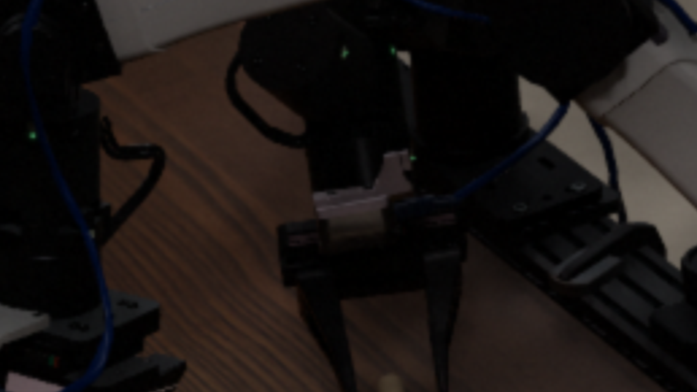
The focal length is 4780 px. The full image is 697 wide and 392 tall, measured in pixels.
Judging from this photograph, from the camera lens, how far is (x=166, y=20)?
226.7 cm

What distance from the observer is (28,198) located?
231.3 cm

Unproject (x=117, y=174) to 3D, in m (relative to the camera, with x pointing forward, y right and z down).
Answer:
(2.883, -0.139, -0.013)

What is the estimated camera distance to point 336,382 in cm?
264.9

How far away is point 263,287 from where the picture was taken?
274.8cm

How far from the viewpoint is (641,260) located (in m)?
2.718

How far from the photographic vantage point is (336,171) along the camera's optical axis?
260.6 cm

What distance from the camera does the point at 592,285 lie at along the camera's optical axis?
267.8cm

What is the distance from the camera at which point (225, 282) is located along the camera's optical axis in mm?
2757

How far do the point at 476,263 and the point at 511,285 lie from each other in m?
0.034

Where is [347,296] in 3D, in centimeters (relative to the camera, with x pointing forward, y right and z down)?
(263.8, -0.1, 5.5)

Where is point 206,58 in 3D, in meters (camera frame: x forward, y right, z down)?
(3.008, -0.089, -0.087)

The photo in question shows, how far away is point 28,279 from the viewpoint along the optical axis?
7.636 feet
